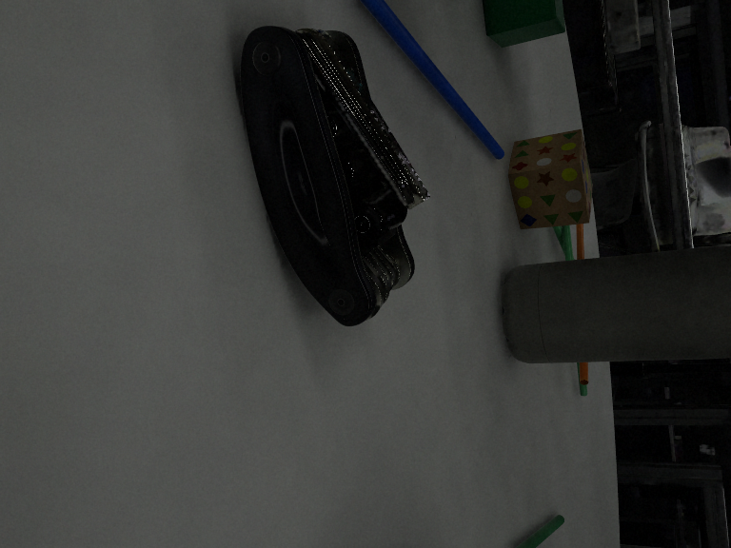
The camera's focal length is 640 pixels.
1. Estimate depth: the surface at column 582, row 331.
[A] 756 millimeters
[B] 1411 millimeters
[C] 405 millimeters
[C] 405 millimeters
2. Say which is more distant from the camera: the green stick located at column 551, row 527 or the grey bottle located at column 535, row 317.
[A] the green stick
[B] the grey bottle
[A] the green stick
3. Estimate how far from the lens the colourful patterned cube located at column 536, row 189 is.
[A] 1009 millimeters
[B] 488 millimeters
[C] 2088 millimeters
[B] 488 millimeters
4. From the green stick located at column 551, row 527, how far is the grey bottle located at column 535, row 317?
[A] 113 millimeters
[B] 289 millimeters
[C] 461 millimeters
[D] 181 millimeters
[D] 181 millimeters
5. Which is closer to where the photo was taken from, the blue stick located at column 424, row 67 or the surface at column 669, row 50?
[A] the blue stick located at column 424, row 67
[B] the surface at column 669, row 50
[A] the blue stick located at column 424, row 67
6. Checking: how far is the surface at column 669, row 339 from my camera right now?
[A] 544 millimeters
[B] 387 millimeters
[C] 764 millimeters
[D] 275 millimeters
[B] 387 millimeters
